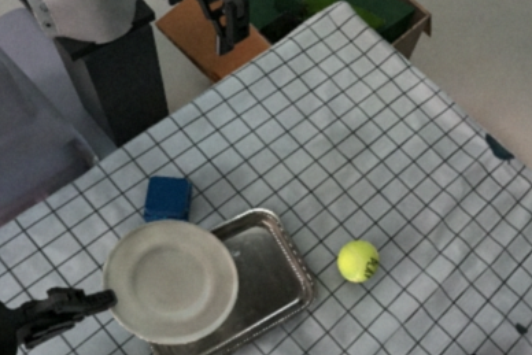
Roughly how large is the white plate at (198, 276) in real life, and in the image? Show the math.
True size ≈ 18.1 cm
Opposite edges: (101, 281), (238, 281)
Size in the image = 238 − 101 = 137 px
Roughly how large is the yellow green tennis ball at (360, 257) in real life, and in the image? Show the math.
True size ≈ 6.6 cm
Opposite edges: (343, 275), (372, 246)
Size in the image = √((372 − 343)² + (275 − 246)²) = 41 px
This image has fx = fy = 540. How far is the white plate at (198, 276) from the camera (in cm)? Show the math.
Distance = focal length × true size / size in the image = 540 × 18.1 / 137 = 71.3 cm
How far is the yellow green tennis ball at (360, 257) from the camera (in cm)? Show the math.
Distance = focal length × true size / size in the image = 540 × 6.6 / 41 = 86.9 cm
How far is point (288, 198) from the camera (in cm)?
92.0
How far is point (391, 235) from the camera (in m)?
0.931
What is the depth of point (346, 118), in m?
1.007
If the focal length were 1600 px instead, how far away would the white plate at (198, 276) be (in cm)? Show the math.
Distance = focal length × true size / size in the image = 1600 × 18.1 / 137 = 211.4 cm
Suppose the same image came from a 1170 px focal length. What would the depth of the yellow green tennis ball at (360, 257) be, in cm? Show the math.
Distance = focal length × true size / size in the image = 1170 × 6.6 / 41 = 188.3 cm
